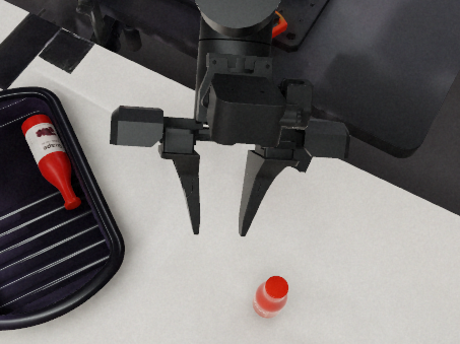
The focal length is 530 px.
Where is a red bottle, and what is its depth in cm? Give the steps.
Location: (60, 173)
Edge pixels: (32, 116), (75, 208)
Apparent size = sqrt((75 - 32)^2 + (208 - 116)^2) = 102 px
Physical size ≈ 11.0 cm
Depth = focal length * physical size / apparent size = 530 * 11.0 / 102 = 57.2 cm
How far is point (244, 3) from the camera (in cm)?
31.8
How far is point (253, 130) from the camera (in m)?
0.354
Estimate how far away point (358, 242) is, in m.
0.527
